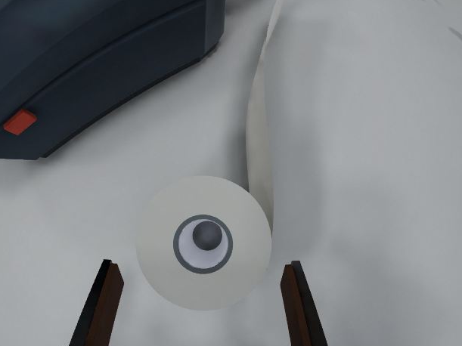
(1) What is the fingertip distance to the point at x=363, y=271 (centimetres)?
Solution: 15.9 cm
(2) Whether the point at x=275, y=104 is to the gripper's right. True or false?
Solution: true
(3) Still short of the point at x=275, y=104 after the jaws advance 30 cm straight ahead? True or false?
Solution: false
